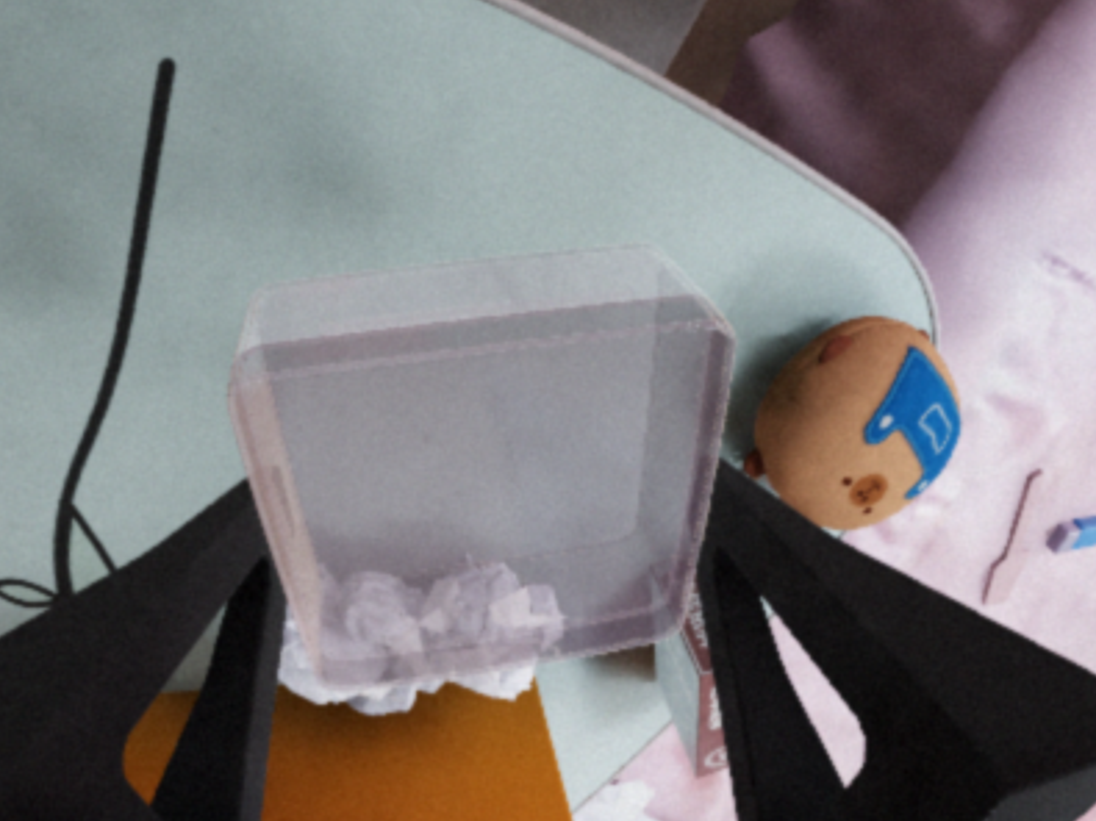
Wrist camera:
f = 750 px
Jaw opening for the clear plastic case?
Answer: roughly 6.3 cm
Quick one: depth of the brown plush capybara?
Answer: Looks like 15.0 cm.
